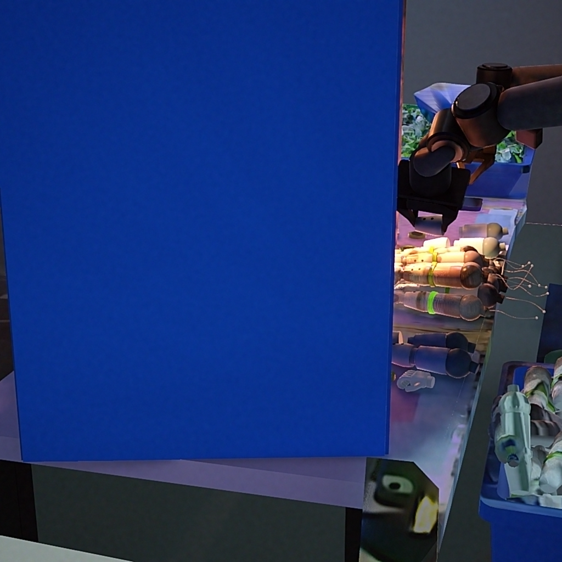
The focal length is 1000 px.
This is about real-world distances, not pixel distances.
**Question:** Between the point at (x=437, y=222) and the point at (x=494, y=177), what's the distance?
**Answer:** About 0.75 m.

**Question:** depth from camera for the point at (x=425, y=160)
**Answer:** About 1.32 m.

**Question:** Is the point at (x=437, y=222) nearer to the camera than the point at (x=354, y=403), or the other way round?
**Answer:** The point at (x=354, y=403).

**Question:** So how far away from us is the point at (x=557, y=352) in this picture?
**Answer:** About 2.38 m.

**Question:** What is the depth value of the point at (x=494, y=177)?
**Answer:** About 2.16 m.

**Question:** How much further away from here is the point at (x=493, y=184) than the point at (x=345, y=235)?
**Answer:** About 1.16 m.

